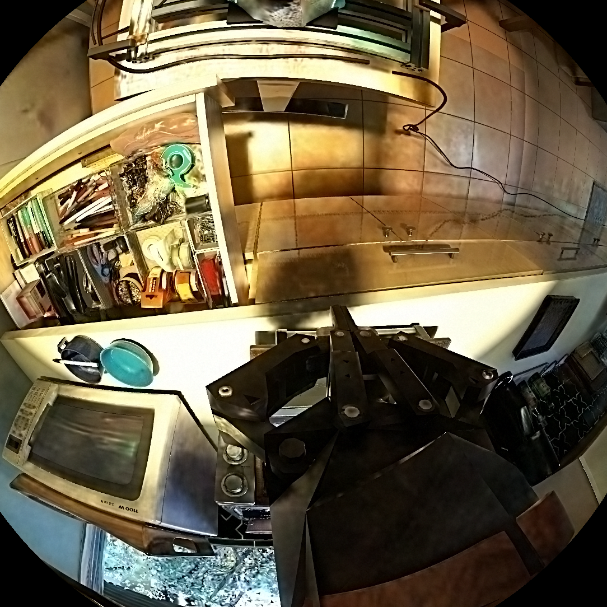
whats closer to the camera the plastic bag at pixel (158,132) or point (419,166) The plastic bag at pixel (158,132) is closest.
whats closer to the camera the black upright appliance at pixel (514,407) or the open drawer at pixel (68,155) The open drawer is closest.
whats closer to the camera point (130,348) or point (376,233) Point (130,348) is closest.
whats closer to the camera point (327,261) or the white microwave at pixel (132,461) The white microwave at pixel (132,461) is closest.
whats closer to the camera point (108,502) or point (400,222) Point (108,502) is closest.
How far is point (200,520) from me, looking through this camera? About 416 millimeters.
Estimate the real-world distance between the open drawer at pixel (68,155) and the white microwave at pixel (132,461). Somewhere around 586 millimeters.
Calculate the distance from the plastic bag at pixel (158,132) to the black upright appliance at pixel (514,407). 1268 millimeters
